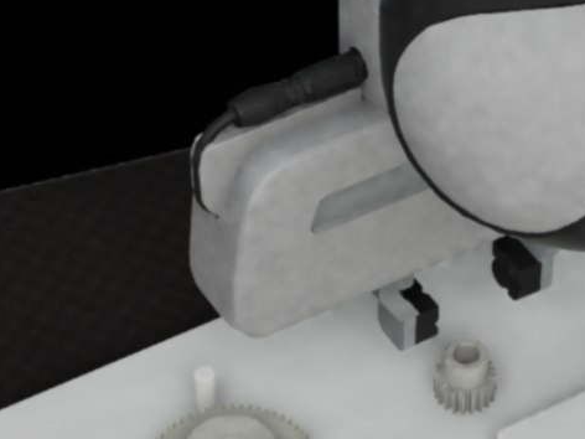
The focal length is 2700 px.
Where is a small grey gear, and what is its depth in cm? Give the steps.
Location: (459, 380)
Edge pixels: (465, 338), (465, 412)
Span in the image = 412 - 338 = 74 px
True span ≈ 2.7 cm
Depth = focal length × true span / span in the image = 2700 × 2.7 / 74 = 98.5 cm
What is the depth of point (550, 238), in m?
0.71
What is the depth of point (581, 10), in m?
0.67
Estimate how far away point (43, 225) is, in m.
1.06
